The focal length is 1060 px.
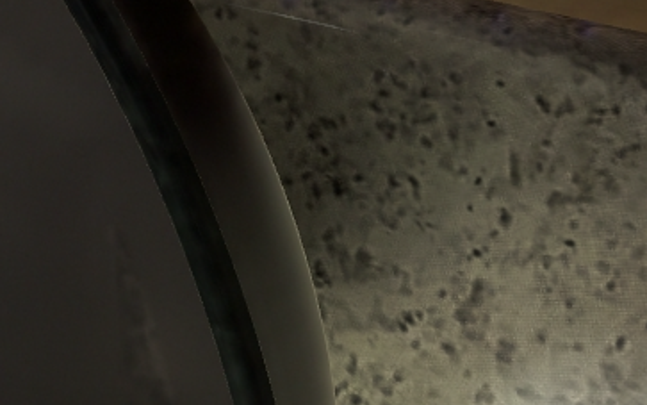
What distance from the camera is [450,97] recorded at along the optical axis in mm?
253

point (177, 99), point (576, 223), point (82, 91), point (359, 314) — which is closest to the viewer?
point (177, 99)

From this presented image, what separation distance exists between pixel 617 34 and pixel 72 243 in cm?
13.5

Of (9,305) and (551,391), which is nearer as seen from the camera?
(9,305)

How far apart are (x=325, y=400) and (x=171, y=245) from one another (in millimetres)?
49

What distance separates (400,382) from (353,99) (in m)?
0.077

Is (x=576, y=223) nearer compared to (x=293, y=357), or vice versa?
(x=293, y=357)

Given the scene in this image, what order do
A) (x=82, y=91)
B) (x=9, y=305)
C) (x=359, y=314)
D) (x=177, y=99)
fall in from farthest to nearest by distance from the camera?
(x=359, y=314), (x=9, y=305), (x=82, y=91), (x=177, y=99)

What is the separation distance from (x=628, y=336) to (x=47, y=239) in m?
0.138

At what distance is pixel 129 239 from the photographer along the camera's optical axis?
0.181 meters

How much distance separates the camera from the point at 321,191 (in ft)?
0.904

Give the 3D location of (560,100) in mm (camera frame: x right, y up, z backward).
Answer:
(54, 23, -242)

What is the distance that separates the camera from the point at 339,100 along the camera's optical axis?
0.266 metres

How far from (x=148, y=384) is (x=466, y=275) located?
10.3 centimetres

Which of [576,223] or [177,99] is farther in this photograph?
[576,223]

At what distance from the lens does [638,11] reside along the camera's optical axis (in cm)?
50.6

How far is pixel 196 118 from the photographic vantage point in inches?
4.74

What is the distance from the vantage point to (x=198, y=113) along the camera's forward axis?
12.2cm

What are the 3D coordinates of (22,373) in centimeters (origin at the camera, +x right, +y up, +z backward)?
(-5.7, -3.3, -20.1)

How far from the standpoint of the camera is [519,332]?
0.262 m

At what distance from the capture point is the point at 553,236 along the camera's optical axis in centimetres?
25.2

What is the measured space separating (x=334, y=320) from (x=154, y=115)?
0.186 metres

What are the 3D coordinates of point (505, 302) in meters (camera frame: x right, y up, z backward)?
(0.045, -0.025, -0.262)
